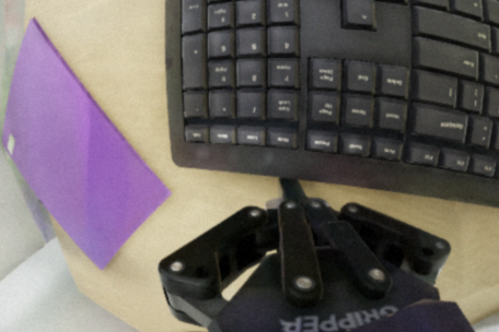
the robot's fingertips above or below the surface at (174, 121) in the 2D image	Below.
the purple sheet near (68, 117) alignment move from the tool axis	Left by 22 centimetres and up by 4 centimetres.
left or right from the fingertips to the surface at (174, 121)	Left.
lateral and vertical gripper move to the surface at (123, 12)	Left by 13 centimetres and up by 14 centimetres.
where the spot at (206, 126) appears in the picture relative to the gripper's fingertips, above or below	Above.
